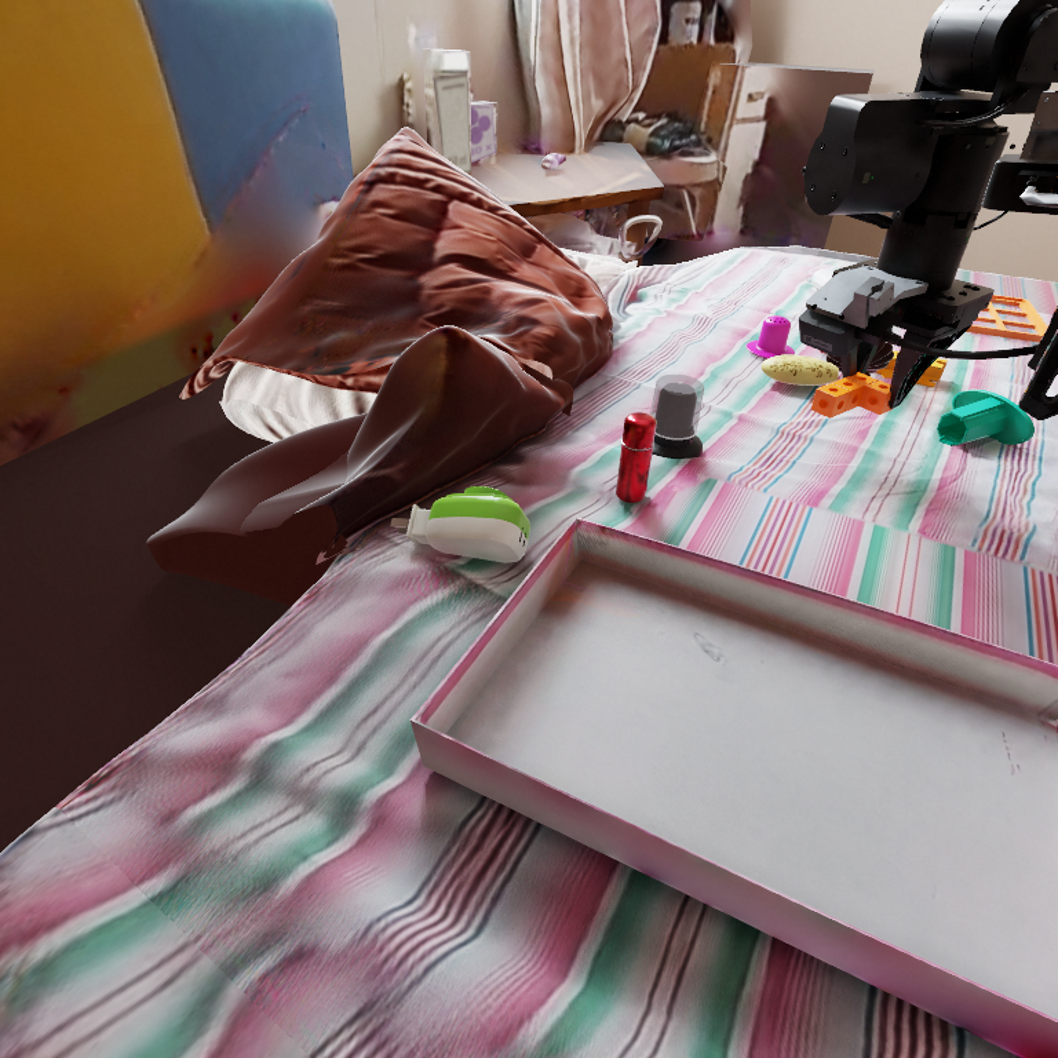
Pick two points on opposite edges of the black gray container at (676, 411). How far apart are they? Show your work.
Physical size ≈ 7.3 cm
Opposite edges: (675, 458), (677, 374)
Size in the image = √((677 − 675)² + (458 − 374)²) = 84 px
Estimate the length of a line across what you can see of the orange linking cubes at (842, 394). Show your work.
Physical size ≈ 6.1 cm
Opposite edges: (814, 397), (889, 391)
Size in the image = √((889 − 814)² + (397 − 391)²) = 75 px
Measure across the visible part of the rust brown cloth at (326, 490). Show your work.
Physical size ≈ 33.3 cm
Opposite edges: (200, 578), (516, 361)
Size in the image = √((516 − 200)² + (578 − 361)²) = 383 px
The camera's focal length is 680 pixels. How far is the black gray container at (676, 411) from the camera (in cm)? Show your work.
Distance from the camera = focal length × physical size / size in the image = 680 × 7.3 / 84 = 59.1 cm
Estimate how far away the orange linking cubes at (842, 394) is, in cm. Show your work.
Distance from the camera = focal length × physical size / size in the image = 680 × 6.1 / 75 = 55.3 cm
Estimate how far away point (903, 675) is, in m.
0.403
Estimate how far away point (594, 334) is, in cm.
73.5
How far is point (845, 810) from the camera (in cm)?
33.0
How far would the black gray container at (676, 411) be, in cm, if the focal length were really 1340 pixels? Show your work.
Distance from the camera = focal length × physical size / size in the image = 1340 × 7.3 / 84 = 116.5 cm
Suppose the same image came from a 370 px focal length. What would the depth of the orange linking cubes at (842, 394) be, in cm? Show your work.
Distance from the camera = focal length × physical size / size in the image = 370 × 6.1 / 75 = 30.1 cm
